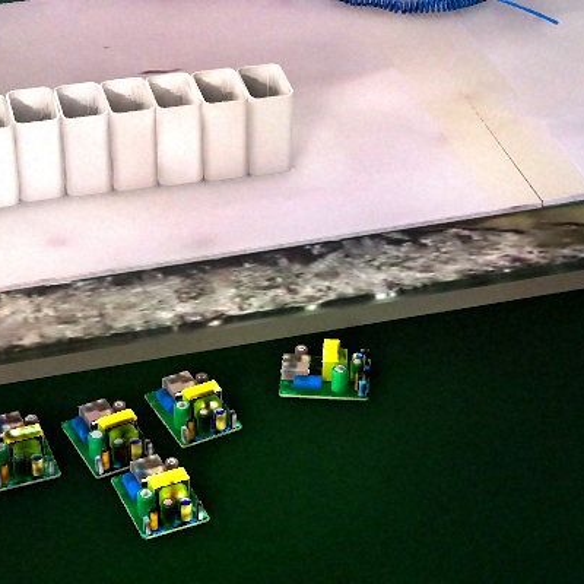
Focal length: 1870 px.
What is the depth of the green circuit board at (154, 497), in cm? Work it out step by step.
Real size: about 3.0 cm
Edges: (128, 511), (189, 481)
Size in the image = sqrt((189 - 128)^2 + (511 - 481)^2) = 68 px
Depth = focal length * real size / size in the image = 1870 * 3.0 / 68 = 82.5 cm
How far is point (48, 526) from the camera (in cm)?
81.9
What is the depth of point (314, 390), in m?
0.890
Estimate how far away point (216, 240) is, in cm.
96.3
